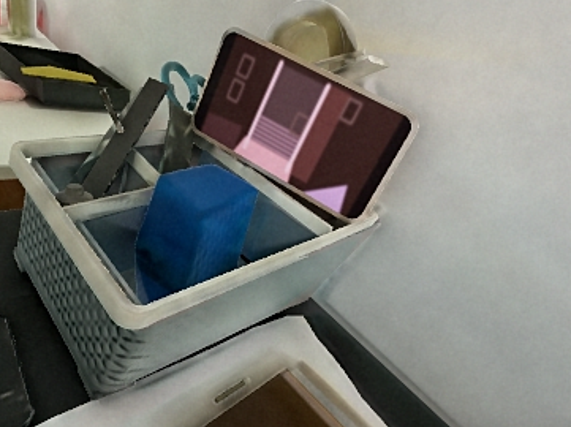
shallower of the black box at pixel <32, 71> and the phone at pixel <301, 106>:
phone
required jaw opening for the phone at pixel <301, 106> (centimeters):
8.6
est. length of the phone at pixel <301, 106> (centimeters):
16.7
